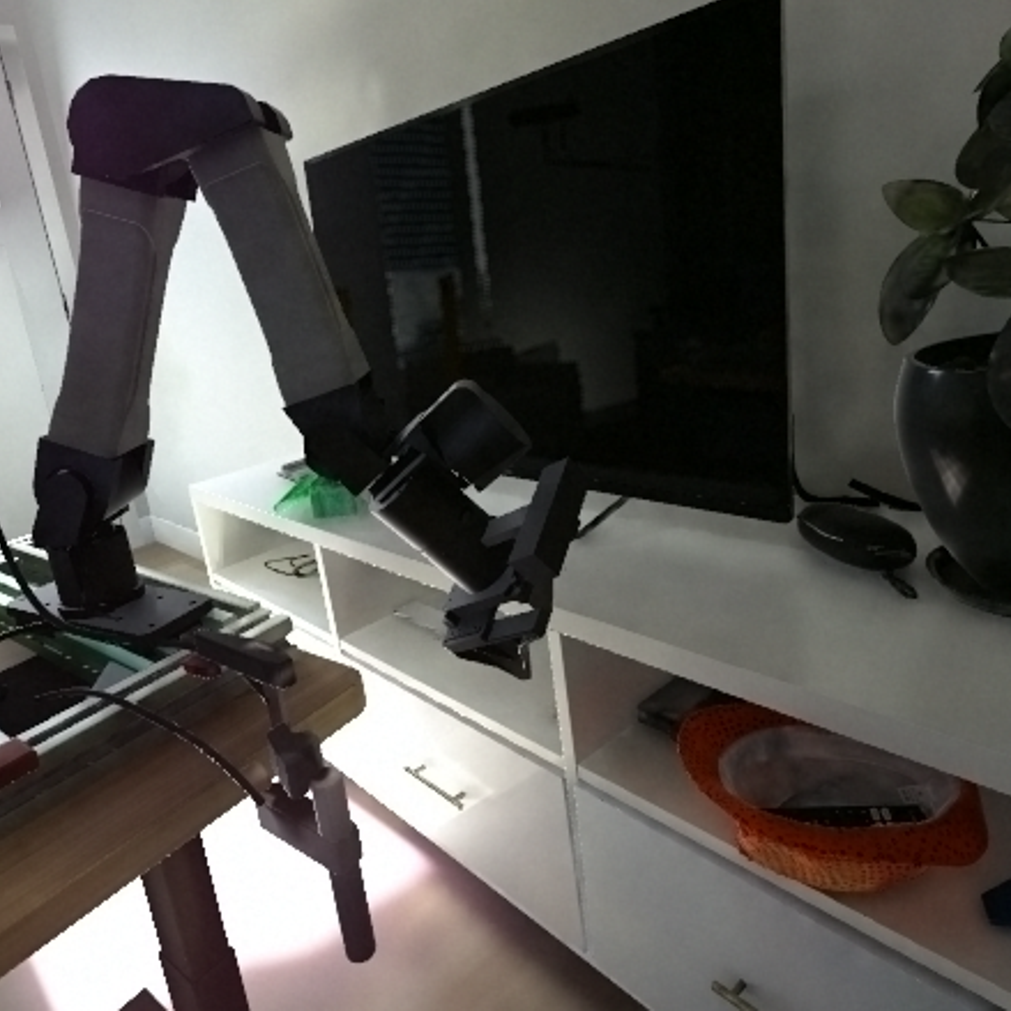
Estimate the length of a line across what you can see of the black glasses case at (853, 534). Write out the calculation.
Real size ≈ 13.5 cm
Edge pixels: (803, 508), (909, 564)
Size in pixels = √((909 - 803)² + (564 - 508)²) = 120 px
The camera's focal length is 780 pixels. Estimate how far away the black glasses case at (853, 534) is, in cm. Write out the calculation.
Distance from the camera = focal length · real size / size in pixels = 780 · 13.5 / 120 = 87.8 cm
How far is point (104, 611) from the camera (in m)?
0.624
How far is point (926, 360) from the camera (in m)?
0.796
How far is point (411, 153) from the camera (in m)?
1.274
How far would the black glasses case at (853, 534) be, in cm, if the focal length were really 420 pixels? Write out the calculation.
Distance from the camera = focal length · real size / size in pixels = 420 · 13.5 / 120 = 47.2 cm
